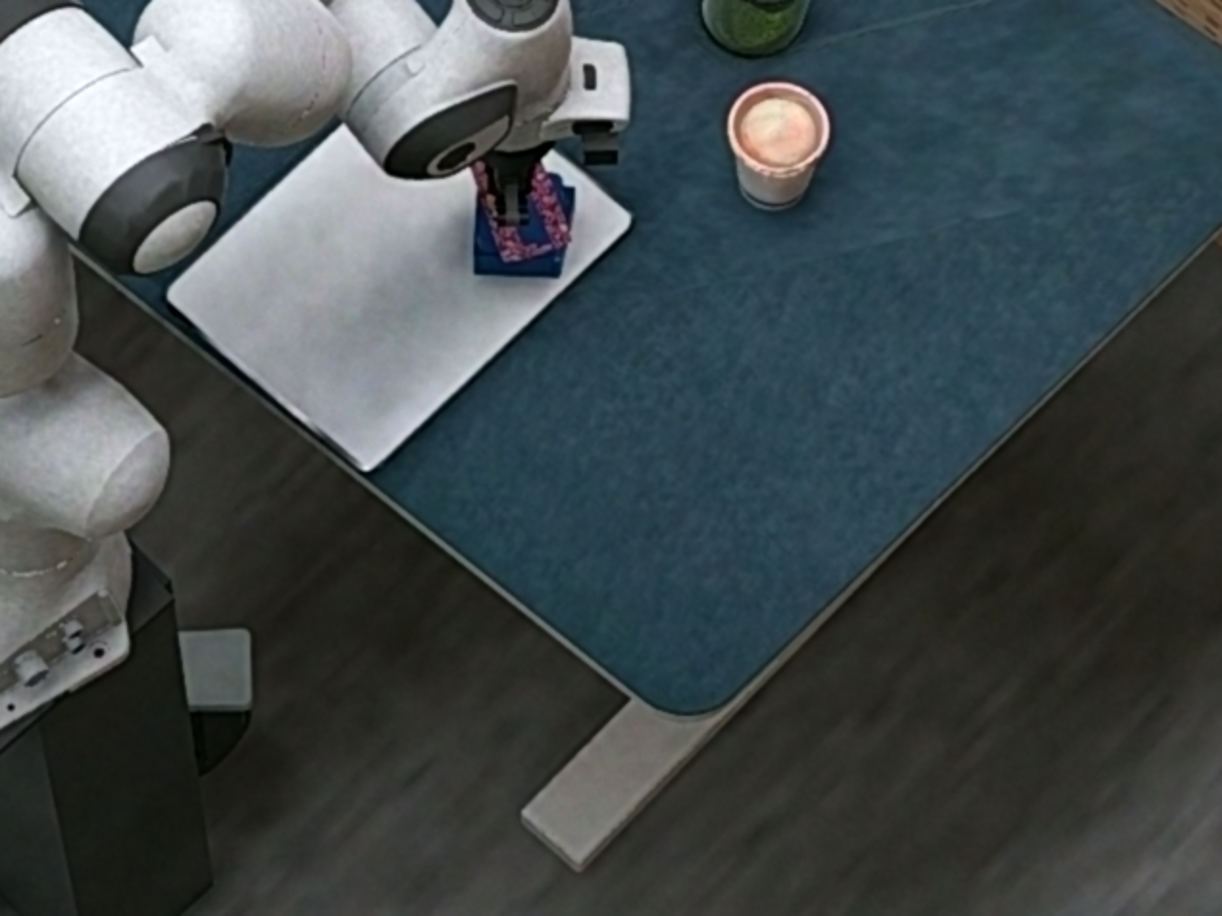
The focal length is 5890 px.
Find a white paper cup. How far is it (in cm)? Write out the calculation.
Position in the image: (784, 187)
Opposite edges: (731, 146), (825, 146)
Apparent size = 825 - 731 = 94 px
True size ~ 7.2 cm
Depth = focal length * true size / apparent size = 5890 * 7.2 / 94 = 451.1 cm
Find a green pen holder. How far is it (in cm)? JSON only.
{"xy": [755, 35], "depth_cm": 460.2}
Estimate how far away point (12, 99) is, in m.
3.859
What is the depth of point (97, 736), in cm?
458.2
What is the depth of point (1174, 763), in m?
5.142
